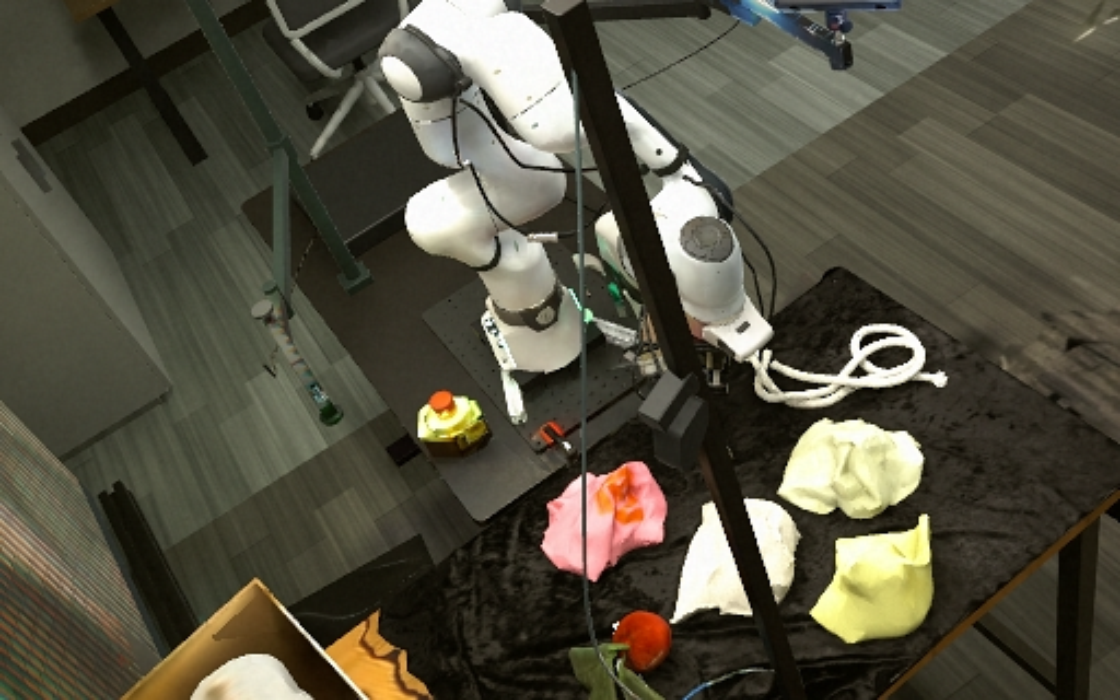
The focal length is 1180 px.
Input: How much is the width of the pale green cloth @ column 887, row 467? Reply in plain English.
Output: The pale green cloth @ column 887, row 467: about 18 centimetres.
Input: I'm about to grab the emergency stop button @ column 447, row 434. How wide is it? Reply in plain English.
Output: The emergency stop button @ column 447, row 434: about 11 centimetres.
